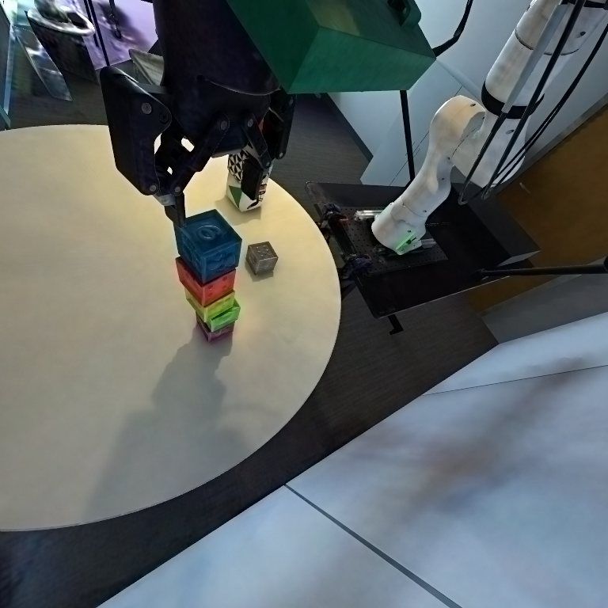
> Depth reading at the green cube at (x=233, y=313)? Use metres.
0.420
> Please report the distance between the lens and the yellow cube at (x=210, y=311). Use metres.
0.362
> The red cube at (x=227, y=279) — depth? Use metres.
0.326
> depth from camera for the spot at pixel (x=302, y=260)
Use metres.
0.654
